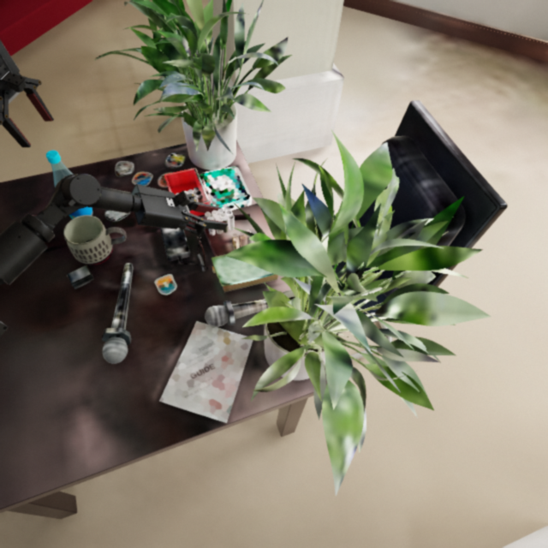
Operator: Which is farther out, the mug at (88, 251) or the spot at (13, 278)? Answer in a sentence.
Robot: It's the mug at (88, 251).
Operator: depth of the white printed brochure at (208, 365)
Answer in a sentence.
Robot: It's about 99.4 cm away.
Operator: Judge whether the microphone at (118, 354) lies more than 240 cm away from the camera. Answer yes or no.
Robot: No.
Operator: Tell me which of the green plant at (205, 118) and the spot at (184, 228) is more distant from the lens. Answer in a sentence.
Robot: I'd go with the green plant at (205, 118).
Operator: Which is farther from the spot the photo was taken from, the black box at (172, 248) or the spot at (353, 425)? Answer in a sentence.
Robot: The black box at (172, 248) is the more distant one.
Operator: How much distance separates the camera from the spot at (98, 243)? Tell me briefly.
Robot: Roughly 107.4 cm.
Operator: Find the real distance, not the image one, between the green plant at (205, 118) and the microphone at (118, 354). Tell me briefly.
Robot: Looks like 70.1 cm.
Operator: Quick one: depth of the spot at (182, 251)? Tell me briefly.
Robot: Roughly 114.0 cm from the viewpoint.
